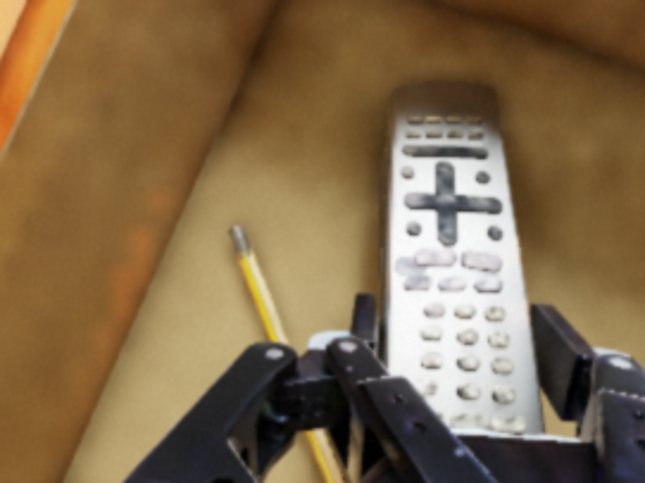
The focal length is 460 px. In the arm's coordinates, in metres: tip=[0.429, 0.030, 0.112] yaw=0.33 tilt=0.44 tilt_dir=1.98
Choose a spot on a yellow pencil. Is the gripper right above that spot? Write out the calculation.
Yellow pencil: pixel (241, 251)
Where the gripper would land: (429, 318)
Offset right in the picture ~ -0.094 m
Offset up in the picture ~ 0.027 m
Picture right, in the arm's axes = (cos(yaw), sin(yaw)) = (cos(0.33), sin(0.33)) = (0.946, 0.324)
Picture up, in the arm's axes = (-sin(yaw), cos(yaw)) = (-0.324, 0.946)
Move = offset right * picture right + offset up * picture up = -0.094 * (0.946, 0.324) + 0.027 * (-0.324, 0.946) = (-0.098, -0.005) m
Goal = tip + move = (0.429, 0.030) + (-0.098, -0.005) = (0.331, 0.025) m
Distance to move = sqrt((-0.098)**2 + (-0.005)**2) = 0.098 m
Lined up (within 0.02 m)? 0.098 >= 0.02, so no
